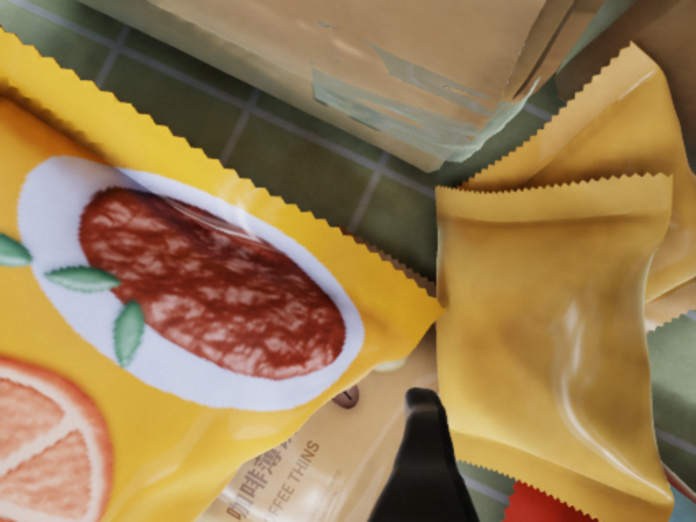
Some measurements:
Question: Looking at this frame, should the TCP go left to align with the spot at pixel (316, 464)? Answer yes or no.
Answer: yes

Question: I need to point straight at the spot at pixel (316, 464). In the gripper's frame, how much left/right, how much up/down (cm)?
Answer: left by 5.8 centimetres, then down by 3.2 centimetres

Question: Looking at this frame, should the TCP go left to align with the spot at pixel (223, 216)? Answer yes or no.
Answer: yes

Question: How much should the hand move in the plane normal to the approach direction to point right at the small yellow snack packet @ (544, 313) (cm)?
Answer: left by 0.5 centimetres, then up by 2.1 centimetres

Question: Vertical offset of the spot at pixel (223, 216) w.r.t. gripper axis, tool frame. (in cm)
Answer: up by 4.1 centimetres

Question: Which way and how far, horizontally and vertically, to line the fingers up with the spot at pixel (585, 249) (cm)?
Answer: right by 0.2 centimetres, then up by 3.6 centimetres

